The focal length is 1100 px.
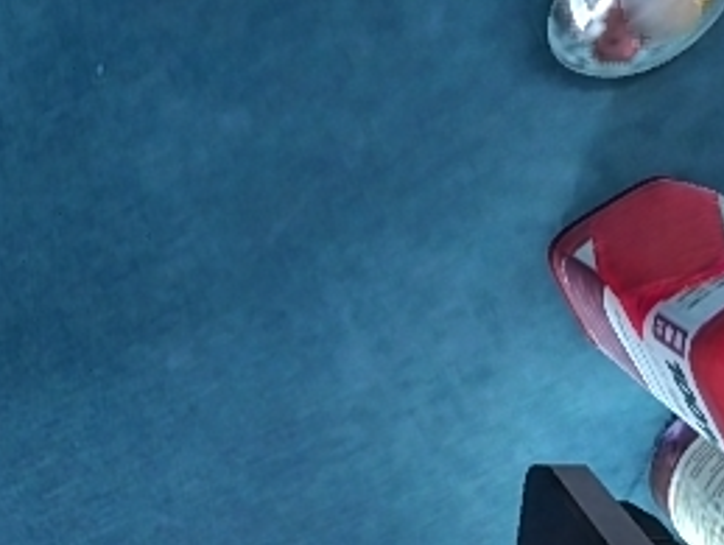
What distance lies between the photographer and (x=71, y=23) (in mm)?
414

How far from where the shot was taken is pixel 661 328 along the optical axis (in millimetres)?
352

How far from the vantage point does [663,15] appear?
0.409 meters

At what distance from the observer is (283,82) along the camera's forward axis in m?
0.431

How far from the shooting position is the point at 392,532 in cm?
48.1

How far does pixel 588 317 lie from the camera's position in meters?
0.439

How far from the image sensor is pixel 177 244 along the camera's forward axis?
0.439 metres

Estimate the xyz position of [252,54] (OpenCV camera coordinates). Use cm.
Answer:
(-4.2, -8.1, 42.7)

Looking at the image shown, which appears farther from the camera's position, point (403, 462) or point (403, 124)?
point (403, 462)

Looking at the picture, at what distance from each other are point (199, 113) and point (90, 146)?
44 mm

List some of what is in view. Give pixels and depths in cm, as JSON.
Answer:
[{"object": "red juice bottle", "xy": [649, 272], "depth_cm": 37.7}]

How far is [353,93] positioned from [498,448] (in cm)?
16.2

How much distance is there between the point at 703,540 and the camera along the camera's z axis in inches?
17.14

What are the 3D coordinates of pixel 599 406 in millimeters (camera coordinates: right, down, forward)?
(100, 58, 480)

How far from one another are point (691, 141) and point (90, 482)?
27.9 centimetres

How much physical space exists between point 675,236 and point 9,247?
0.247 meters
